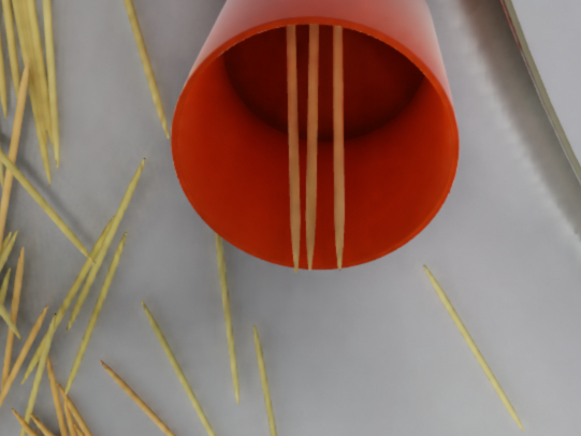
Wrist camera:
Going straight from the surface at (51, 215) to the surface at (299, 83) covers 0.06 m.
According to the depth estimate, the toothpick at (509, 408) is 0.22 m from the camera.
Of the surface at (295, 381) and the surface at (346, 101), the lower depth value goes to the surface at (346, 101).
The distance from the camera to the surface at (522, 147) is 0.18 m.
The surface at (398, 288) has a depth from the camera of 0.20 m.
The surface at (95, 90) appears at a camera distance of 0.18 m.
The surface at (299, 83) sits 0.17 m from the camera.
